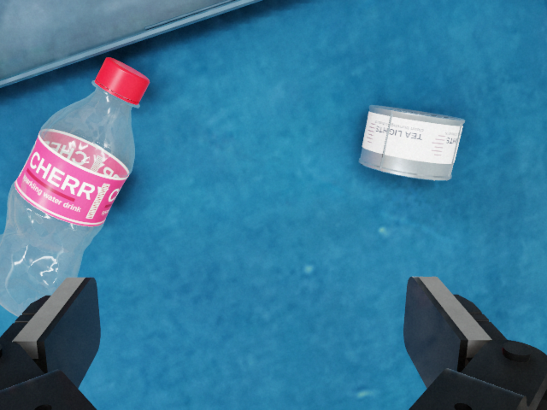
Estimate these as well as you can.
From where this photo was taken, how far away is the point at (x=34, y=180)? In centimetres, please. 30.9 cm
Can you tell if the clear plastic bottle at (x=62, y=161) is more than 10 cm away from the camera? yes
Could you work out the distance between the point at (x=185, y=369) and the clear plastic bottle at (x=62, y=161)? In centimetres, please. 19.2 cm
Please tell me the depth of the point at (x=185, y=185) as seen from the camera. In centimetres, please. 37.1 cm
